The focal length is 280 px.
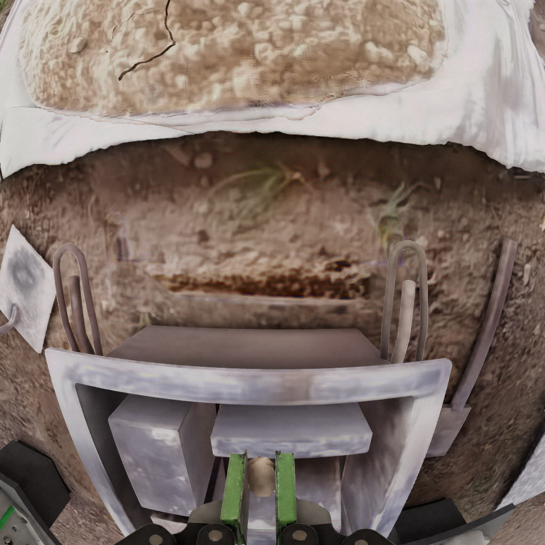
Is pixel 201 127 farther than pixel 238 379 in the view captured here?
Yes

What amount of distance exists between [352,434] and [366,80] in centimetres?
25.9

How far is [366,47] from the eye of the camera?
17.4 cm

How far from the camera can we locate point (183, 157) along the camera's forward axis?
0.228 metres

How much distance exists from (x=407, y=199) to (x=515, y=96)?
0.215m

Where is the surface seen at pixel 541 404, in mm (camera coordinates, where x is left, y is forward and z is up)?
(-461, 279, -227)

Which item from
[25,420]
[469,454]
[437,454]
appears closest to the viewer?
[437,454]

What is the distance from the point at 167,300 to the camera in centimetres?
24.9

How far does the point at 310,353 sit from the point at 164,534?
0.153 meters

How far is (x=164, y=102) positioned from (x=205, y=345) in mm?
203

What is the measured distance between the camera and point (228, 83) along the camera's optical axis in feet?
0.609

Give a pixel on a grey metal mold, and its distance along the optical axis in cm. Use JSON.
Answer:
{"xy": [151, 426], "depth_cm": 13.3}

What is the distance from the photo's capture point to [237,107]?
0.195 metres

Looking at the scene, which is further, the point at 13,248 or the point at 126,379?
the point at 13,248

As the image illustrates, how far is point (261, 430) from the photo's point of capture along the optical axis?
141 millimetres

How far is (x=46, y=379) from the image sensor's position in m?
0.285

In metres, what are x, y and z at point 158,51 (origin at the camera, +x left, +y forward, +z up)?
(0.097, 0.171, 0.187)

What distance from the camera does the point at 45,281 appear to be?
9.58 inches
